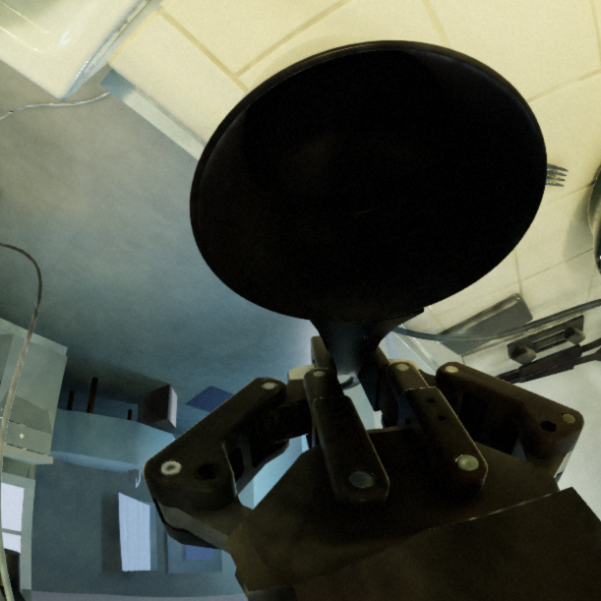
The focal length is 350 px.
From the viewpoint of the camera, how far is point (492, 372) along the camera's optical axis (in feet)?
1.875

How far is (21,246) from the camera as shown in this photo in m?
1.370

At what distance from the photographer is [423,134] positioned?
0.344 feet

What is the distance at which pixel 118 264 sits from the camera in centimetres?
158.7

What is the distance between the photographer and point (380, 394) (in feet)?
0.439

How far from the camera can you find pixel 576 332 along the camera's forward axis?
432 millimetres

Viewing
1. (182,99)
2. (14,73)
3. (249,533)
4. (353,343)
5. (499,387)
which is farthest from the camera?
(14,73)

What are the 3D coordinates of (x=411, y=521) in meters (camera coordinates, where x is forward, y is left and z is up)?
(0.061, -0.024, -0.046)

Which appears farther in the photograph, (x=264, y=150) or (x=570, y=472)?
(x=570, y=472)

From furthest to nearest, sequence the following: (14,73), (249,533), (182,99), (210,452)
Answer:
(14,73), (182,99), (210,452), (249,533)

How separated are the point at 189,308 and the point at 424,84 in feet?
6.566

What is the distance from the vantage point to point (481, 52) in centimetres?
14.8

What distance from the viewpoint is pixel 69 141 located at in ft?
3.265

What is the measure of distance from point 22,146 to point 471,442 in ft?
5.053

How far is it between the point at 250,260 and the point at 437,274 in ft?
0.208

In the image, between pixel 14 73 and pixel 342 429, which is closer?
pixel 342 429

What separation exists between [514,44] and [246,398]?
234 millimetres

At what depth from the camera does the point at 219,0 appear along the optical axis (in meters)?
0.123

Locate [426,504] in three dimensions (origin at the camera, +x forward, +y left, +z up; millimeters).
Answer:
(65, -29, -45)

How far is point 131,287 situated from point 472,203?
1.919 metres

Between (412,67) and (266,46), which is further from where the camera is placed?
(266,46)

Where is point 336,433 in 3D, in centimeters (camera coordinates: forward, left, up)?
(8.3, -0.9, -3.3)
